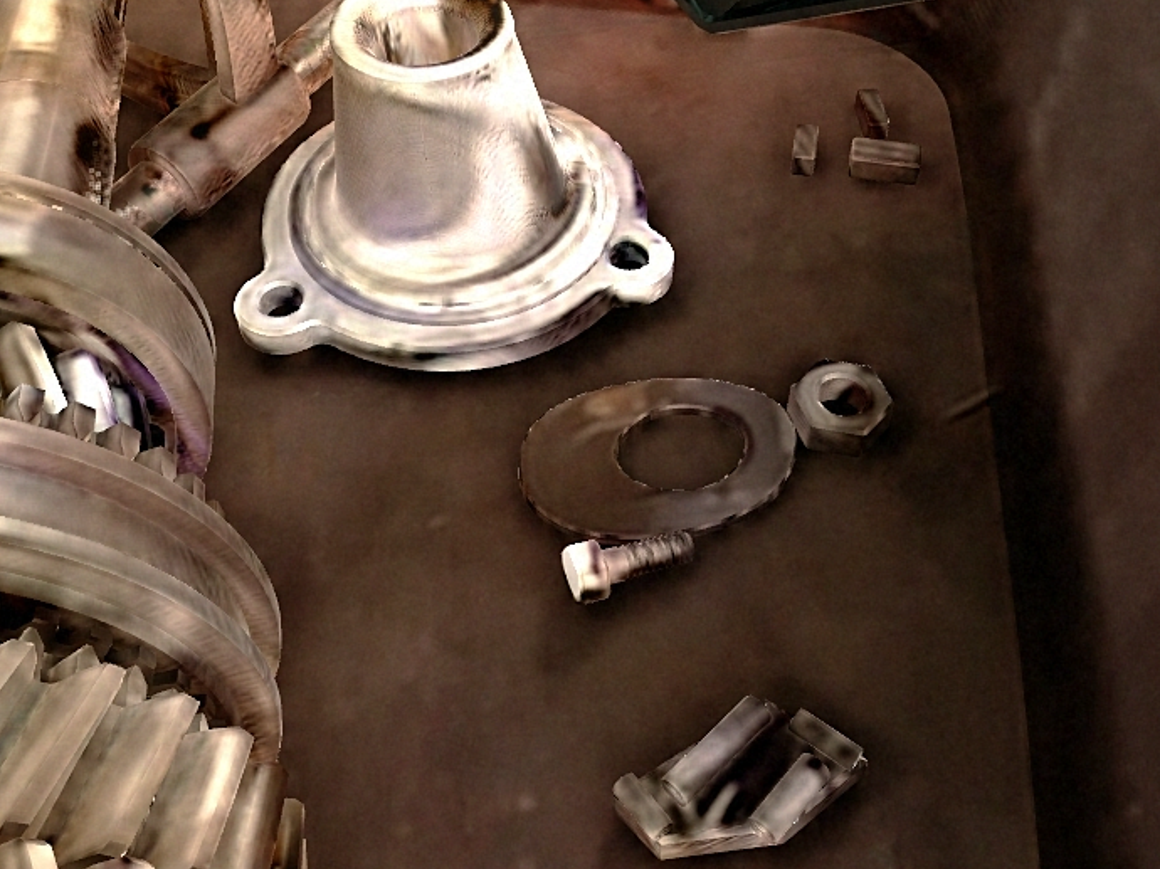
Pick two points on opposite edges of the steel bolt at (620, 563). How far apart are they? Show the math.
Real size: about 2.3 cm
Endpoints: (563, 578), (694, 545)
Size in the image = sqrt((694 - 563)^2 + (578 - 545)^2) = 135 px
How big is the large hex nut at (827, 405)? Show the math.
Real size: about 1.9 cm
Endpoints: (788, 399), (890, 416)
Size in the image = sqrt((890 - 788)^2 + (416 - 399)^2) = 103 px
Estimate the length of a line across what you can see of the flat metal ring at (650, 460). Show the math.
Real size: about 5.2 cm
Endpoints: (519, 477), (796, 442)
Size in the image = sqrt((796 - 519)^2 + (477 - 442)^2) = 279 px
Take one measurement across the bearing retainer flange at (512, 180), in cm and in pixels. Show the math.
Real size: about 7.7 cm
Endpoints: (289, 156), (645, 195)
Size in the image = sqrt((645 - 289)^2 + (195 - 156)^2) = 358 px
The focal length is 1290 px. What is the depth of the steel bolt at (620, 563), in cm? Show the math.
Depth = focal length * real size / size in the image = 1290 * 2.3 / 135 = 22.0 cm
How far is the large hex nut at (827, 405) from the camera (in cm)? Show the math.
Depth = focal length * real size / size in the image = 1290 * 1.9 / 103 = 23.8 cm
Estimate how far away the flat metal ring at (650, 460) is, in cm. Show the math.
Depth = focal length * real size / size in the image = 1290 * 5.2 / 279 = 24.0 cm
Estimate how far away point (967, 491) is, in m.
0.236
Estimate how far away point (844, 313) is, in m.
0.265
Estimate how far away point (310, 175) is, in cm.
27.0
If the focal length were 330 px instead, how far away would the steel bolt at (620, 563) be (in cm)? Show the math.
Depth = focal length * real size / size in the image = 330 * 2.3 / 135 = 5.6 cm
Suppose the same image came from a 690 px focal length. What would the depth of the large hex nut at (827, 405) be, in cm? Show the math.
Depth = focal length * real size / size in the image = 690 * 1.9 / 103 = 12.7 cm
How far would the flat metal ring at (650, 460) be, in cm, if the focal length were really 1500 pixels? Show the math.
Depth = focal length * real size / size in the image = 1500 * 5.2 / 279 = 28.0 cm
